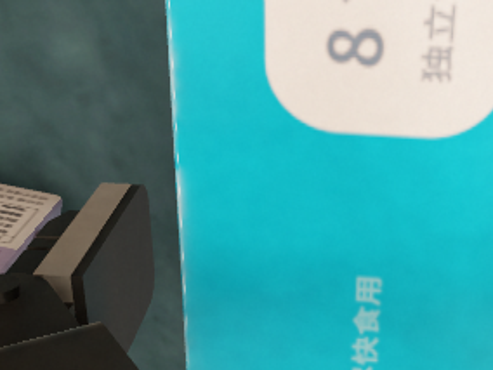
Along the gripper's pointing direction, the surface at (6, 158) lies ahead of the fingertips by 4.2 inches.
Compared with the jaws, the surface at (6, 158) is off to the left.
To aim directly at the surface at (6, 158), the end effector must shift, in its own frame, down.
